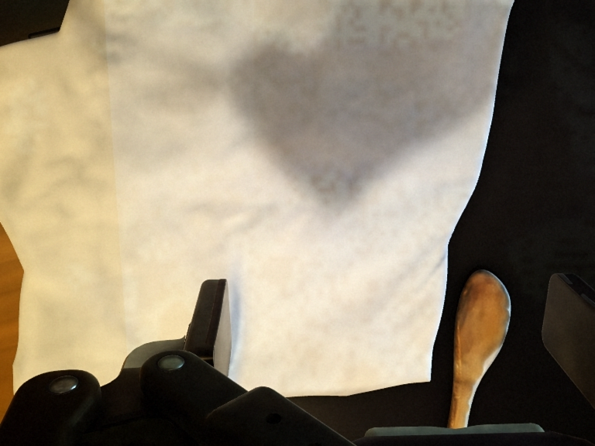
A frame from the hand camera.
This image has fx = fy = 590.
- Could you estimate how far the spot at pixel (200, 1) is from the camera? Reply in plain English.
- 31.7 cm, roughly.
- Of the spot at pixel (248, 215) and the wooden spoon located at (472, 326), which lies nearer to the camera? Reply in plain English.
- The spot at pixel (248, 215) is closer.
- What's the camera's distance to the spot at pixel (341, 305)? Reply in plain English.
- It's about 38.9 cm away.
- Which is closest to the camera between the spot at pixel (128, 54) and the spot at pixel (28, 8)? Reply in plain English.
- The spot at pixel (128, 54) is closest.
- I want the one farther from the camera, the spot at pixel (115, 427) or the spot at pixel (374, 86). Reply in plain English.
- The spot at pixel (374, 86) is further away.
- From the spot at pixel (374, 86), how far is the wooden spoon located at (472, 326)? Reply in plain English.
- My estimate is 18.5 cm.
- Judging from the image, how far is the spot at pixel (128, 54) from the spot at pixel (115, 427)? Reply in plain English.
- Just about 25.6 cm.
